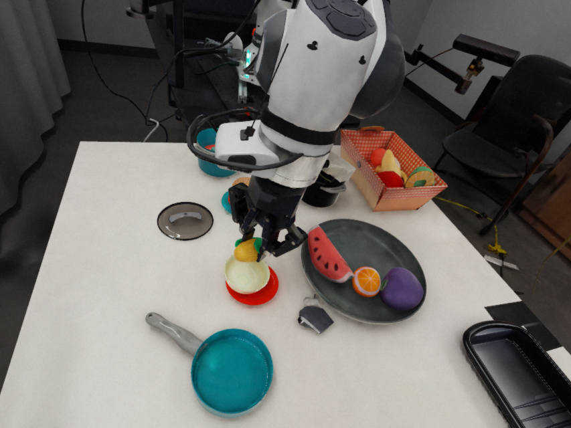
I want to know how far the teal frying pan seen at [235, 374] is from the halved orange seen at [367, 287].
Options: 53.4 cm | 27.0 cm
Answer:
27.0 cm
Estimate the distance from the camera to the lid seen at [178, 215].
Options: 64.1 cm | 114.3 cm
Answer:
64.1 cm
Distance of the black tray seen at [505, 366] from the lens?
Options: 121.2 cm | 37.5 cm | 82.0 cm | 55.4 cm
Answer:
55.4 cm
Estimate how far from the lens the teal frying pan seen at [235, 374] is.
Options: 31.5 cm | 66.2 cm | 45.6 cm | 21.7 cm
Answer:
45.6 cm
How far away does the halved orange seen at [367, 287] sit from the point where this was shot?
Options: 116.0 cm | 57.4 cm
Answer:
57.4 cm
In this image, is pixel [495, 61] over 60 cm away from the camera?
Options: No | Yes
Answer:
Yes
